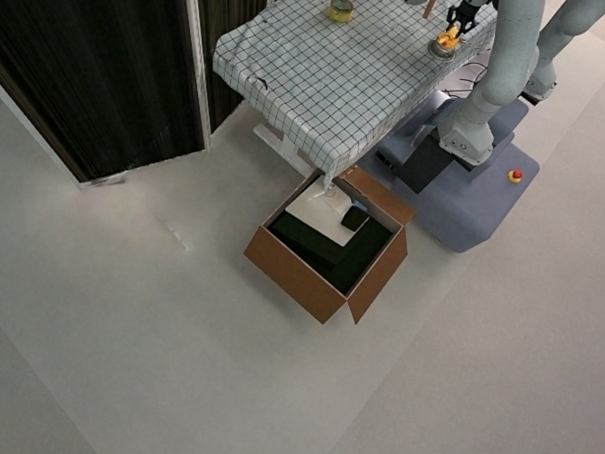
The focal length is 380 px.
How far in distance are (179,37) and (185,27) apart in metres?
0.047

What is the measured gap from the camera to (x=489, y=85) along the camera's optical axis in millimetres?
1143

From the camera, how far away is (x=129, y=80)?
134.9 cm

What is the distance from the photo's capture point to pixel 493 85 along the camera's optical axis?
113.5 centimetres

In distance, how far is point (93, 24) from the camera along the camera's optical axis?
109.5 centimetres

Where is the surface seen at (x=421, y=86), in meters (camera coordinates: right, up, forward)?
(0.499, 0.600, 1.606)

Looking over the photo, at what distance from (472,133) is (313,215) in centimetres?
65.2

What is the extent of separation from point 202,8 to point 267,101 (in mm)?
397

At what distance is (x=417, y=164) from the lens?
1.662 meters

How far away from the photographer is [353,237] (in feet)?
5.015

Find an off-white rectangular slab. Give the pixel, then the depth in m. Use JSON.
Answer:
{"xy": [314, 211], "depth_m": 1.534}

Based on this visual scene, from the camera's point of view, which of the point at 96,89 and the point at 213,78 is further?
the point at 213,78

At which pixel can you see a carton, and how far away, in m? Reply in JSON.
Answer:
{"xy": [323, 276], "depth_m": 1.542}

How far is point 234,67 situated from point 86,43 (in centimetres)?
53.1

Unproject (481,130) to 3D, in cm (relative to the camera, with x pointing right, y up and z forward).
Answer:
(63.7, 35.4, 138.9)

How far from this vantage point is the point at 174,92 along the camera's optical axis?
1.506 metres

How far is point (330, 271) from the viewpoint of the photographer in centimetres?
155.5

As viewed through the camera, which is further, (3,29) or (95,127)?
(95,127)

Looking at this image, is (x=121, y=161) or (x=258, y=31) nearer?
(x=258, y=31)
